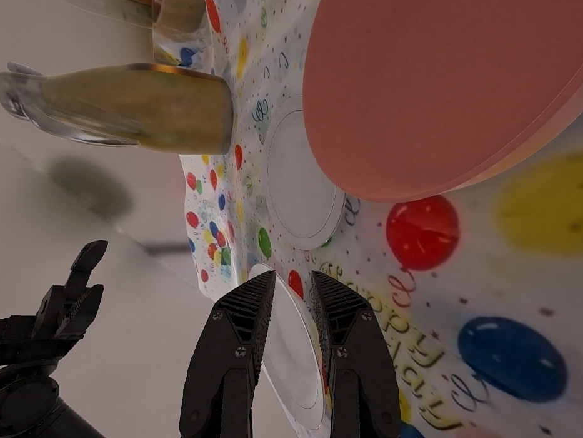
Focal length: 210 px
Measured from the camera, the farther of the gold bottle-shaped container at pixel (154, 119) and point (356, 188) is the gold bottle-shaped container at pixel (154, 119).
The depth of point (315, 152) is 12.1 centimetres.
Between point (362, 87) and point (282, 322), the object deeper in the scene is point (282, 322).
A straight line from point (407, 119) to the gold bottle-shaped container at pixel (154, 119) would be 34.1 centimetres long.
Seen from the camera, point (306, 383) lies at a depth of 26.3 centimetres.
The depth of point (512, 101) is 8.6 centimetres.
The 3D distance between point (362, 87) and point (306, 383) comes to 32.3 centimetres.
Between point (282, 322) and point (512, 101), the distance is 32.5 centimetres.
